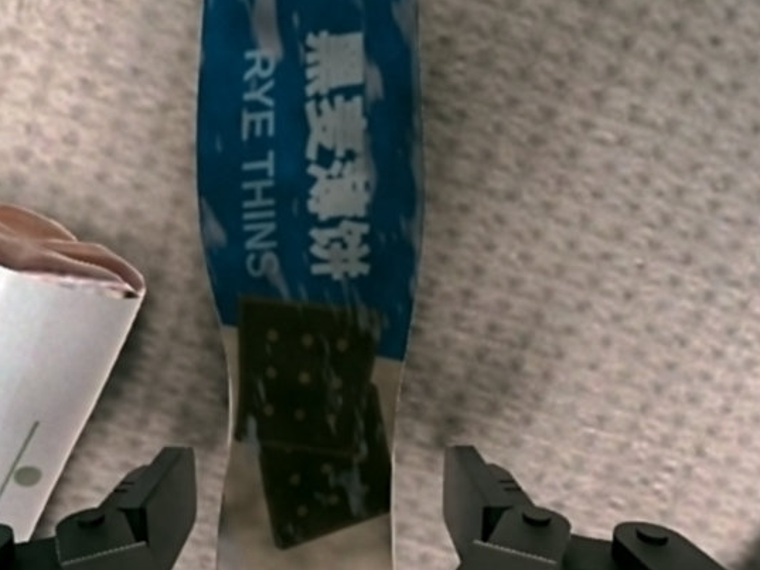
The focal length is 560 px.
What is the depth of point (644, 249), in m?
0.164
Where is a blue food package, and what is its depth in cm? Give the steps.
Pixel: (266, 161)
Edge pixels: (202, 243), (423, 239)
Size in the image = sqrt((423 - 202)^2 + (243 - 239)^2) = 221 px
True size ≈ 4.7 cm
Depth = focal length * true size / size in the image = 560 * 4.7 / 221 = 11.9 cm
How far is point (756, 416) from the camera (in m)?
0.174
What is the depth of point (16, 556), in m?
0.102
